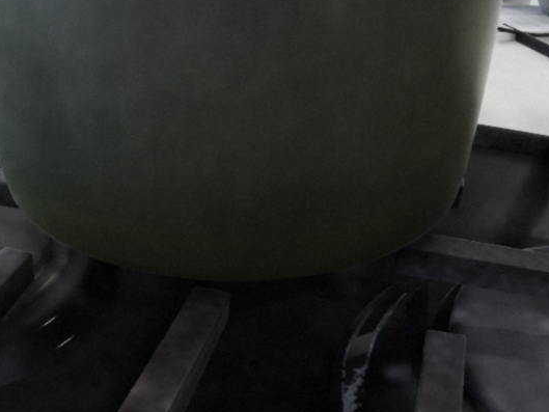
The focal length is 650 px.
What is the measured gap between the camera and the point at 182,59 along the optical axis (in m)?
0.12

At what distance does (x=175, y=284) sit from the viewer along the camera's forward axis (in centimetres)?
24.1

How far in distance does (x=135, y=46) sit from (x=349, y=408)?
123mm

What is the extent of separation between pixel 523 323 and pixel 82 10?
150mm

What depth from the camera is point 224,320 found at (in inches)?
6.09

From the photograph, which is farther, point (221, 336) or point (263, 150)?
point (221, 336)

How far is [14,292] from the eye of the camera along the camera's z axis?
0.524ft

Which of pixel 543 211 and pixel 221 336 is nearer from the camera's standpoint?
pixel 221 336

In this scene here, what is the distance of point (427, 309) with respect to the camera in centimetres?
22.2

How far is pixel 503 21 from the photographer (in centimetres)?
53.0

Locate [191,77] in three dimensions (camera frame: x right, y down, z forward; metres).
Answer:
(-0.015, -0.025, 0.121)

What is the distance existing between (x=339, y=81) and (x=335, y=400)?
10.7 centimetres

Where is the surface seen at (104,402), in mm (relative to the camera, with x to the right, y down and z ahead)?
(-51, 60, 186)

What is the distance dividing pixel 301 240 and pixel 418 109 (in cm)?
3.9

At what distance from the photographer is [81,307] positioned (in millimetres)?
219

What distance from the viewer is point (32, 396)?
0.606 ft
